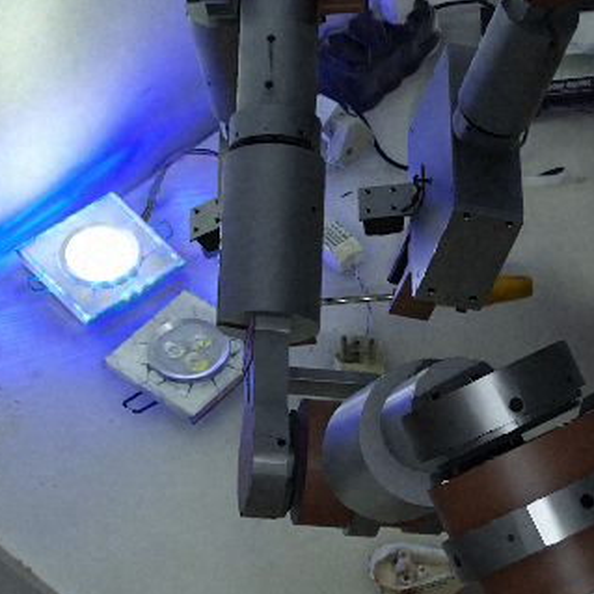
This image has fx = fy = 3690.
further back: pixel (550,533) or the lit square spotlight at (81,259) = lit square spotlight at (81,259)
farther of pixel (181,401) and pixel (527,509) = pixel (181,401)
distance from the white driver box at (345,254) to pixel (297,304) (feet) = 1.5
